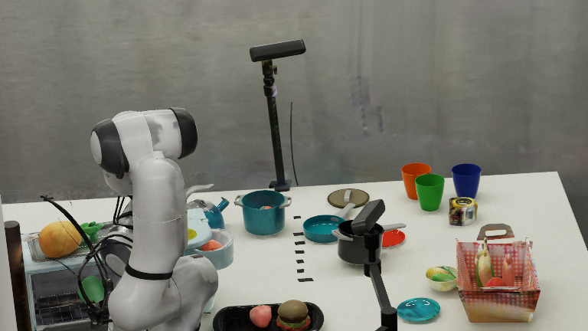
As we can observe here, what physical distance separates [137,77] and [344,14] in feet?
1.973

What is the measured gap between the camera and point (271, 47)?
4.998m

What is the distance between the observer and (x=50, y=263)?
14.474 ft

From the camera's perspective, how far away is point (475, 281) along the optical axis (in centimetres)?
464.8

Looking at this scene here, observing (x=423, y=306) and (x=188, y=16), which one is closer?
(x=423, y=306)

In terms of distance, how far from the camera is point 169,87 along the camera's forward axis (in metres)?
5.356

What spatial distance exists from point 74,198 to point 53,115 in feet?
0.848

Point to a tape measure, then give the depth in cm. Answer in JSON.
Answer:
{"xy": [463, 207], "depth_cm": 492.3}

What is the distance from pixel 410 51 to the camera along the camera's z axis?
5.347 metres

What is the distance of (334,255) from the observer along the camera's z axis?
4.818 meters

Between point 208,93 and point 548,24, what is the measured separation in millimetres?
964

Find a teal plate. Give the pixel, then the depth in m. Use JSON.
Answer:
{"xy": [409, 306], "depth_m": 4.556}

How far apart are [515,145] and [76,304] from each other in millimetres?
1545

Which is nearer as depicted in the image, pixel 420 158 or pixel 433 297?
pixel 433 297

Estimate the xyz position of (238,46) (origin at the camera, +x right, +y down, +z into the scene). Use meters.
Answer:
(-0.154, -0.329, 5.316)

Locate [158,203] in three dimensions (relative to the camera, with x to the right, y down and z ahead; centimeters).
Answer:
(-26.9, 7.5, 380.6)

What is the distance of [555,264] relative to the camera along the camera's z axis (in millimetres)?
4720

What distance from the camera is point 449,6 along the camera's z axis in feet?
17.358

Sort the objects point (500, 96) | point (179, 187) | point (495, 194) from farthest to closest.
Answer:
point (500, 96) → point (495, 194) → point (179, 187)
